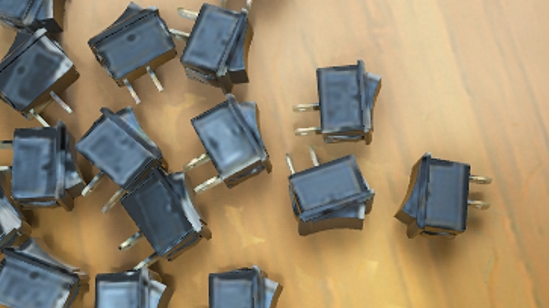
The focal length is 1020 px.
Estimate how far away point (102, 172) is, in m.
0.268
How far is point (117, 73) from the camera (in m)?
0.274
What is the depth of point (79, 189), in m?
0.267
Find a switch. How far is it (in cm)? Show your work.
Location: (162, 198)
Opposite edges: (142, 182), (173, 261)
Span in the image = √((173 − 142)² + (261 − 182)²) = 85 px
Physical span ≈ 2.3 cm
Depth = focal length × physical span / span in the image = 1020 × 2.3 / 85 = 27.6 cm
